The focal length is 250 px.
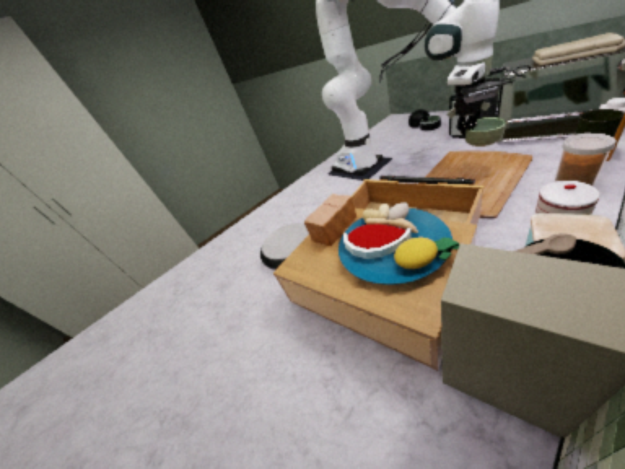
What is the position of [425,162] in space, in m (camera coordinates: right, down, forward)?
(0.513, -0.323, 1.090)

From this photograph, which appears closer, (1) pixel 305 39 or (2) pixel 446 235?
(2) pixel 446 235

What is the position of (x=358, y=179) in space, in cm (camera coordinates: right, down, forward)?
(22.3, -25.2, 115.0)

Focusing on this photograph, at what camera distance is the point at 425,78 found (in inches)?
56.81

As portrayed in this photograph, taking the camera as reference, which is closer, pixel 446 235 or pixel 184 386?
pixel 446 235

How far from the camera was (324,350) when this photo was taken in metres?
0.58

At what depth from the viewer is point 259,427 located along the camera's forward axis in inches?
19.99

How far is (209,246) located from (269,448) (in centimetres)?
81.6

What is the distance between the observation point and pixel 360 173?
1.15 m

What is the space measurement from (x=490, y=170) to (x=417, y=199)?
0.33 meters

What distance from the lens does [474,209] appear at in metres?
0.61

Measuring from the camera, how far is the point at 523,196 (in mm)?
744

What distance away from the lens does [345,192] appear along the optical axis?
1102 millimetres

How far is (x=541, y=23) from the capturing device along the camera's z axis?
3.303ft

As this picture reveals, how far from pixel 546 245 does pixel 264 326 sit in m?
0.64

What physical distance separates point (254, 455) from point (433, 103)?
1801 mm

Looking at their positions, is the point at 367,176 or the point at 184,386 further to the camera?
the point at 367,176
